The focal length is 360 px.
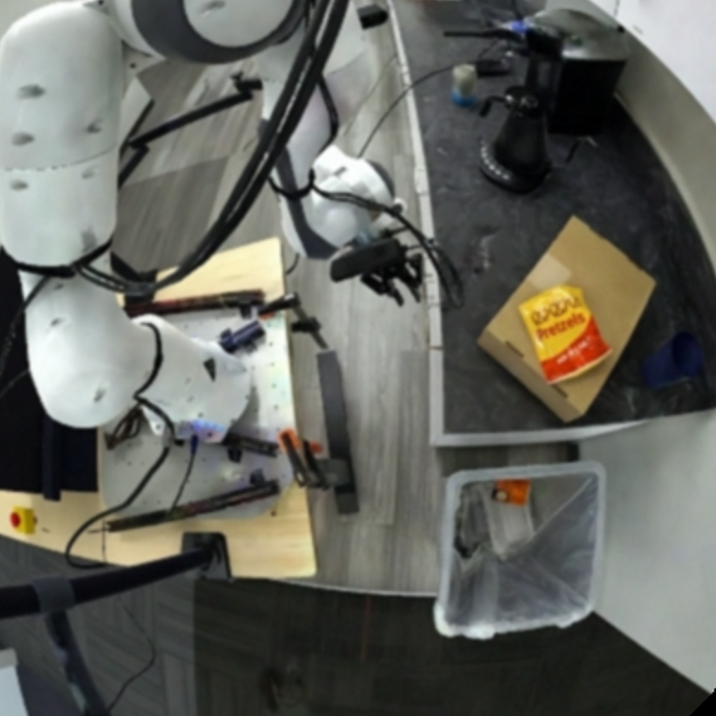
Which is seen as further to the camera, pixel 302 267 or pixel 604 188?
pixel 302 267

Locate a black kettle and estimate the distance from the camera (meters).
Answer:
(522, 149), 0.623 meters

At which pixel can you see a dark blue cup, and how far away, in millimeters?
(683, 355), 474 millimeters

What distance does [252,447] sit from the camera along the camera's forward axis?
22.96 inches

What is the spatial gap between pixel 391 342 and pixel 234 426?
3.379ft

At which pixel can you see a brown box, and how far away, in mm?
(628, 285), 522 mm

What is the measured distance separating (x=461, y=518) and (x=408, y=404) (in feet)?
1.689

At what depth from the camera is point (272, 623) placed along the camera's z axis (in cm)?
125.1

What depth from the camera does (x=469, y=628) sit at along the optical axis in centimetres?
58.9

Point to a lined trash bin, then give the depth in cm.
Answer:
(503,601), 67.1 cm

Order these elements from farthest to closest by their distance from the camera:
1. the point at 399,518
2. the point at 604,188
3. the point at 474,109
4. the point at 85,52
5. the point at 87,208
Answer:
1. the point at 399,518
2. the point at 474,109
3. the point at 604,188
4. the point at 87,208
5. the point at 85,52

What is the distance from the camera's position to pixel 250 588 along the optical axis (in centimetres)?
131.3

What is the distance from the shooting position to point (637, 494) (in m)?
0.762

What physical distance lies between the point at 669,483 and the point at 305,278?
5.474ft

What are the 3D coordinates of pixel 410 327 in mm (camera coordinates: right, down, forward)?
(230, -131, 1566)

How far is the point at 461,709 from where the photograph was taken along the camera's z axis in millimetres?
1001

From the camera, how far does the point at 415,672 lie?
3.619 feet

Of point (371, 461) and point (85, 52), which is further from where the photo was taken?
point (371, 461)

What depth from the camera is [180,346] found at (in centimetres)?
42.6

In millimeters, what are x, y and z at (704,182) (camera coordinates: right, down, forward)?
(746, -346, 445)

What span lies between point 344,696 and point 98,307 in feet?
5.795

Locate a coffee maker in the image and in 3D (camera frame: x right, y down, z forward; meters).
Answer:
(575,46), at (0.522, -0.690, 0.494)
